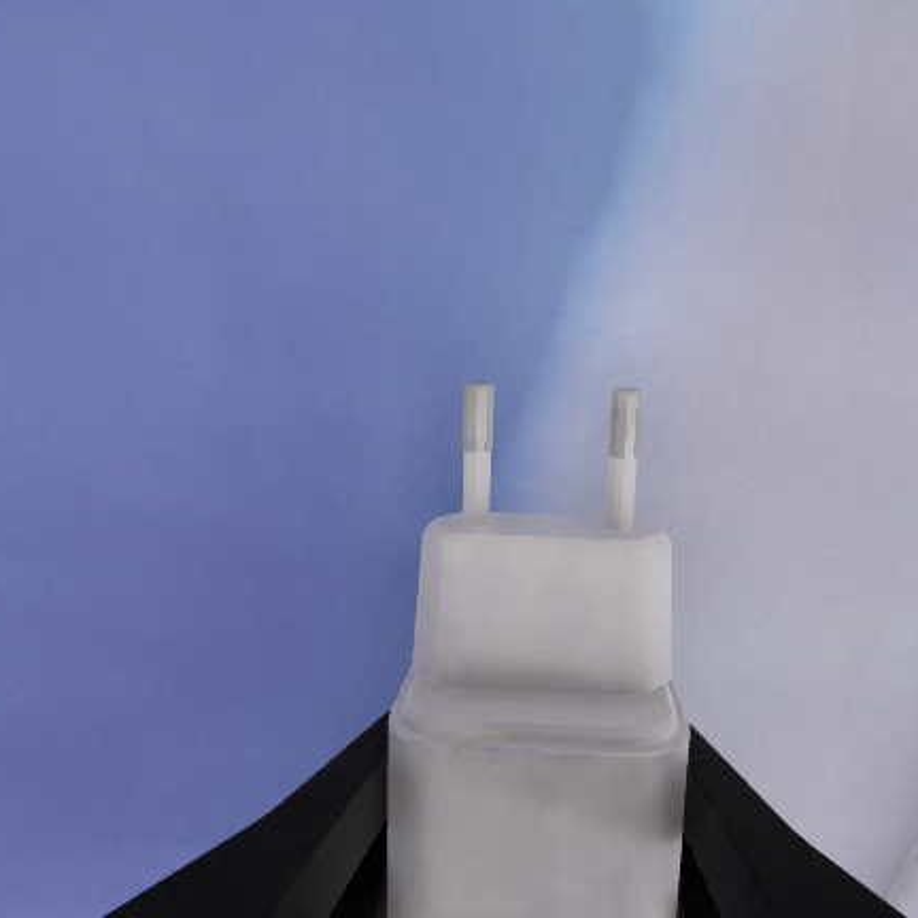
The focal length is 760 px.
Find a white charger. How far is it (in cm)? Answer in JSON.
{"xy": [593, 804], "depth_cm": 8.9}
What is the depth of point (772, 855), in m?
0.072
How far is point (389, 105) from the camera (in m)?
0.107
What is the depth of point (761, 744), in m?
0.167
